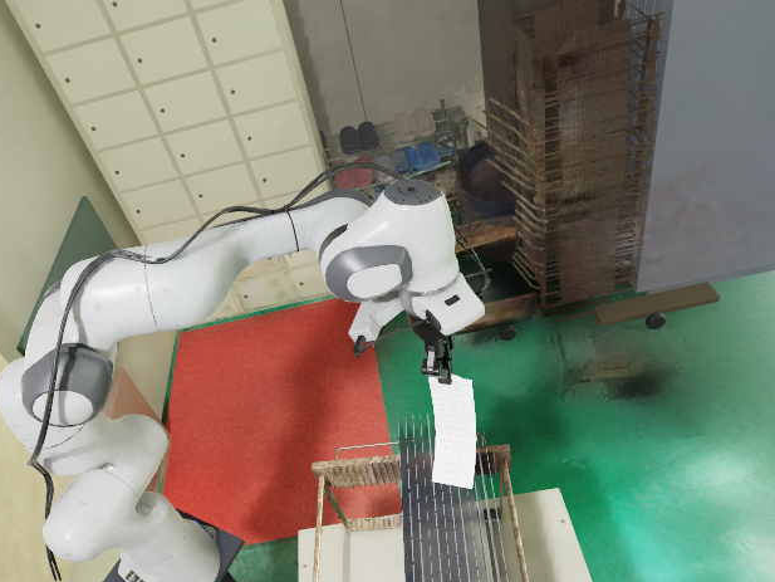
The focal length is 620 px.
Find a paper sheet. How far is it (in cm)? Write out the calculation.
Pixel: (452, 426)
Endpoints: (435, 432), (475, 431)
Span in pixels = sqrt((475 - 435)^2 + (432 - 431)^2) = 40 px
Physical span ≈ 6.9 cm
Depth = focal length * physical span / span in pixels = 620 * 6.9 / 40 = 107.0 cm
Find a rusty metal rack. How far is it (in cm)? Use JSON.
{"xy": [391, 470], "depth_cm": 131.7}
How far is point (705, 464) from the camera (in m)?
2.183
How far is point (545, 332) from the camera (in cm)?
278.0
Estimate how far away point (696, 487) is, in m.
2.133
